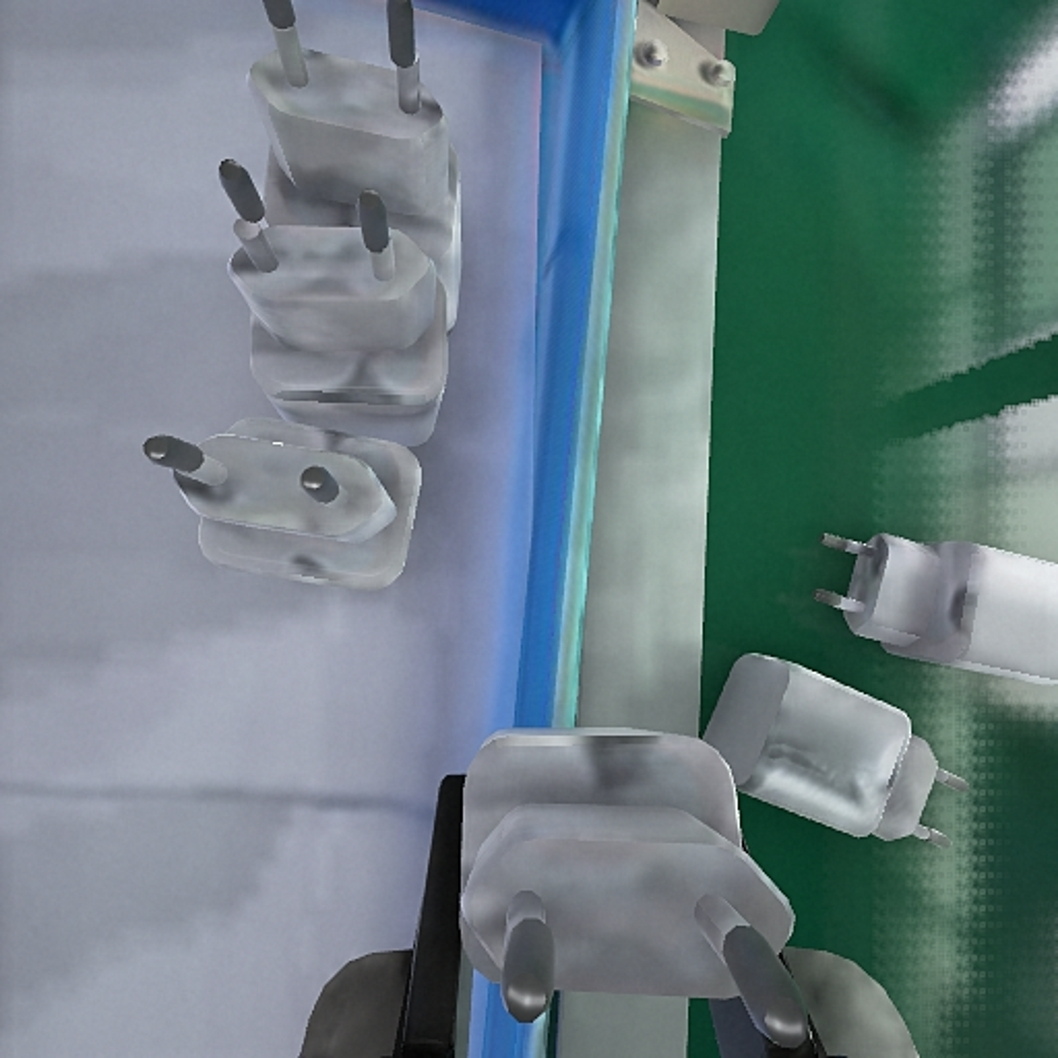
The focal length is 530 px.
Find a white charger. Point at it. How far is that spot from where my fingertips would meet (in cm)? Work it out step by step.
Where the fingertips would meet: pixel (578, 796), depth: about 10.1 cm
White charger: pixel (558, 808), depth: about 7.0 cm
Forward = object depth - fingertip depth = 7.0 - 10.1 = -3.1 cm
Right of the fingertips: about -0.6 cm
Down from the fingertips: about -1.4 cm
Distance = sqrt(forward^2 + right^2 + down^2) = sqrt((-3.1)^2 + (-0.6)^2 + (-1.4)^2) = 3.5 cm
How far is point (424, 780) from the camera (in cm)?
14.5
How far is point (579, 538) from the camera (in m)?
0.137
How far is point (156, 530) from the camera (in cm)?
14.0
